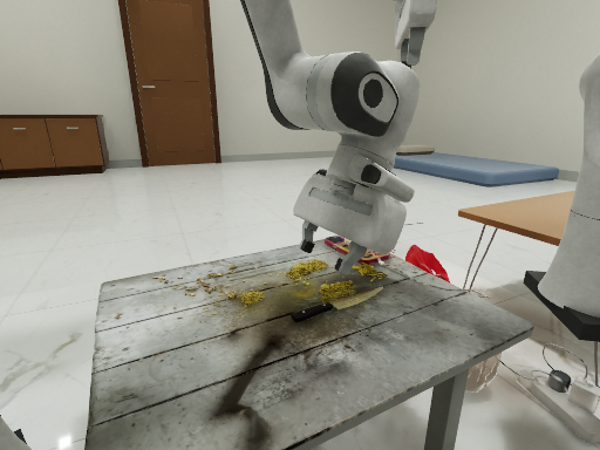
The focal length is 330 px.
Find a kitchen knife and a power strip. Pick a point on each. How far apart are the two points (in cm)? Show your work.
Kitchen knife: pixel (345, 302), depth: about 54.5 cm
Power strip: pixel (578, 420), depth: about 65.3 cm
Gap in the image plane: about 54.0 cm
Depth gap = 65.3 - 54.5 = 10.8 cm
Distance = sqrt(gap in the image plane^2 + depth gap^2) = sqrt(54.0^2 + 10.8^2) = 55.1 cm
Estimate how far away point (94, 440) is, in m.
0.32
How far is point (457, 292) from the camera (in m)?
0.59
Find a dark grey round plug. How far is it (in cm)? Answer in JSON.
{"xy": [559, 383], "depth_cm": 71.3}
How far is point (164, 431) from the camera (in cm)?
32.7
